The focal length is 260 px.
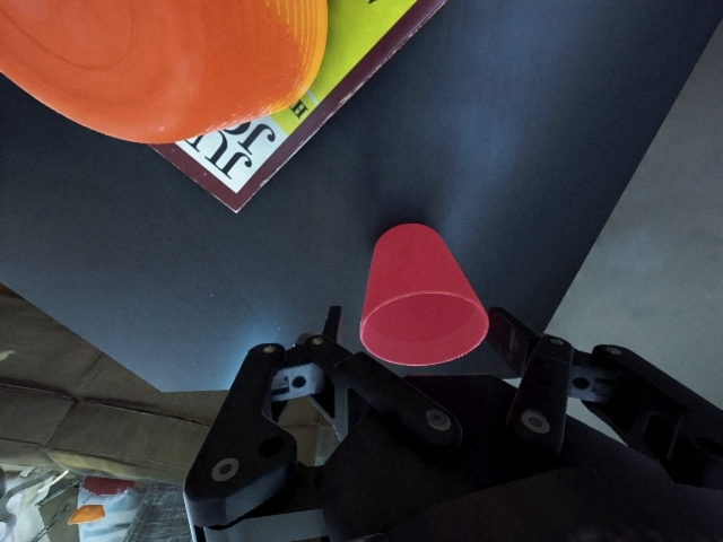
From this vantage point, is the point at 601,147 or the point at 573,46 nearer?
the point at 573,46

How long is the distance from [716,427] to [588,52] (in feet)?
0.55

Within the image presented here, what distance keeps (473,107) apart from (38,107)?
0.845 feet

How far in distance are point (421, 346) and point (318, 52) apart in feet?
0.58

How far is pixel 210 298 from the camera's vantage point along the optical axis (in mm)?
271

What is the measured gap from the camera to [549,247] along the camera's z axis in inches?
8.61

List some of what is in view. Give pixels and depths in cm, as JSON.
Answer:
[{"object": "red cup", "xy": [442, 328], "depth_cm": 19.3}]

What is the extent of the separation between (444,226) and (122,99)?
0.19 m

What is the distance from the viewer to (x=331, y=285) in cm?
25.4

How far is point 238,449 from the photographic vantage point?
0.06 metres

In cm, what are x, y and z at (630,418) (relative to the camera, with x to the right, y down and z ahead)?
(10.2, 5.6, 10.0)

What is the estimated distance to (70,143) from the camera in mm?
171

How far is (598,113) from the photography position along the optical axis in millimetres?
153

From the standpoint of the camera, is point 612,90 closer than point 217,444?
No

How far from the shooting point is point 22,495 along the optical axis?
2.679 ft

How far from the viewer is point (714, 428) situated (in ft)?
0.23

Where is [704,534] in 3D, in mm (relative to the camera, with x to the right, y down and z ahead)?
(38, 29, 29)

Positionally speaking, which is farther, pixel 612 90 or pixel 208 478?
pixel 612 90
